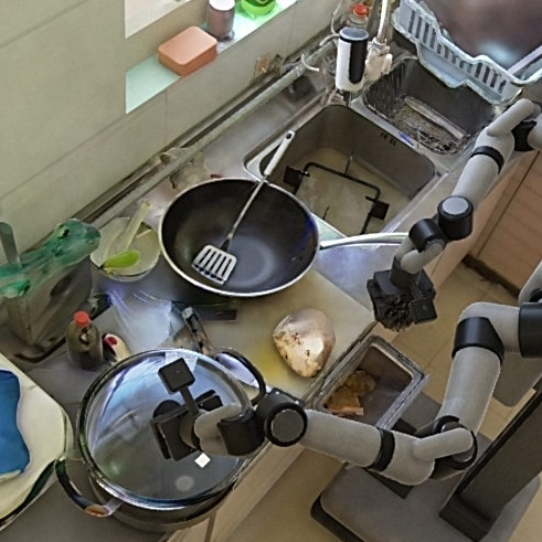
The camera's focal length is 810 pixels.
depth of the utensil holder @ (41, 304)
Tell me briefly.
1.50 m or so.
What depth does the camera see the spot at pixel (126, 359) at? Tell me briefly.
1.41 m or so.
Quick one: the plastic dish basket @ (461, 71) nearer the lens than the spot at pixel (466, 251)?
Yes
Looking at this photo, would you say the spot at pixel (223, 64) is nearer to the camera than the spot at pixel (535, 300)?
No
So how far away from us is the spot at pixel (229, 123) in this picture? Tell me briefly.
The camera is 1.86 m from the spot at pixel (229, 123).
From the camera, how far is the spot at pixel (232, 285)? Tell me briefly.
About 1.71 m from the camera.
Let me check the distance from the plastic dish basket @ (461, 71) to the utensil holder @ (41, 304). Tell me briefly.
About 1.32 m.
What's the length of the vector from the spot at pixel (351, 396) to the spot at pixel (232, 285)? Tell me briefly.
approx 0.39 m
